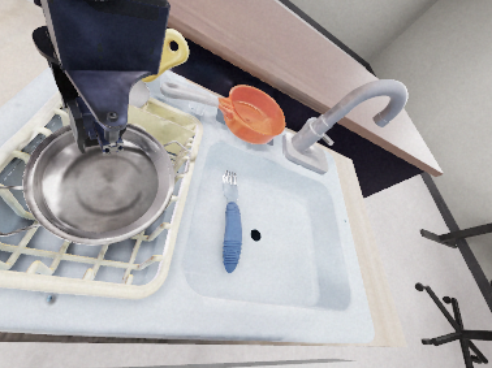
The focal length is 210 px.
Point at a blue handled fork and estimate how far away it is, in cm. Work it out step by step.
Location: (231, 228)
Edges: (232, 171), (232, 271)
Span in pixels = 271 - 171 = 100 px
Actual span ~ 13.2 cm
Distance = focal length * actual span / span in pixels = 210 * 13.2 / 100 = 27.7 cm
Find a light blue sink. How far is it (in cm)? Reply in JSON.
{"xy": [320, 285], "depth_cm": 29.2}
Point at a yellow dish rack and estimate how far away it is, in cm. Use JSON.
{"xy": [151, 120], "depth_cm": 23.2}
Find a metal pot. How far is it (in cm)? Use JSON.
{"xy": [73, 212], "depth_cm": 16.9}
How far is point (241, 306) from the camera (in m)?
0.183
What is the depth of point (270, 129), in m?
0.329
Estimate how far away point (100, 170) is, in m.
0.186
